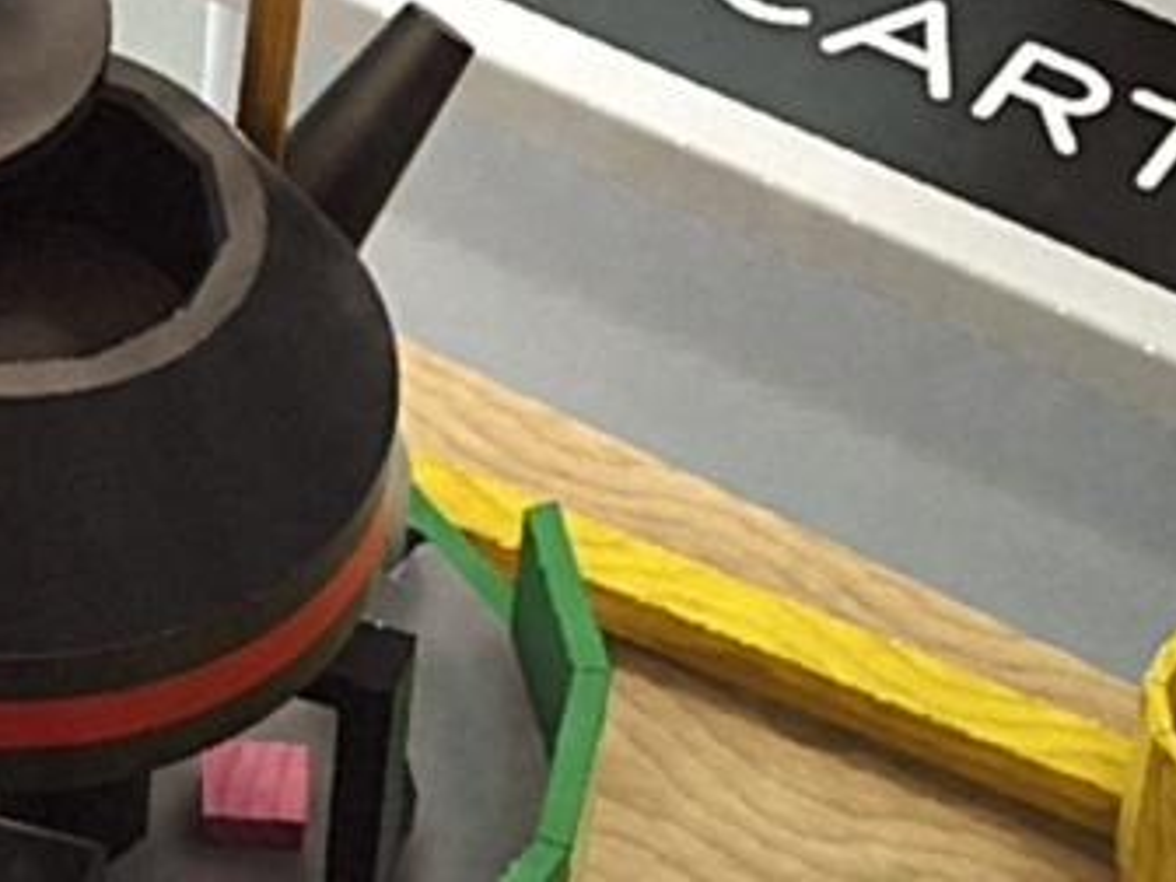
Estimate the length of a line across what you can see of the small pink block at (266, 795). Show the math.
Physical span ≈ 1.4 cm
Edge pixels: (200, 791), (307, 799)
Span in the image = √((307 - 200)² + (799 - 791)²) = 107 px
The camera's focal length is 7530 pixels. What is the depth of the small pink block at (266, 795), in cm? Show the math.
Depth = focal length × physical span / span in the image = 7530 × 1.4 / 107 = 98.5 cm
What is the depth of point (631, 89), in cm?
127.5
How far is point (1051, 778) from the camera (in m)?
1.05
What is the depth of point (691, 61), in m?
1.28
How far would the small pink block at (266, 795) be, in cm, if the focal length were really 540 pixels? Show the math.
Depth = focal length × physical span / span in the image = 540 × 1.4 / 107 = 7.1 cm
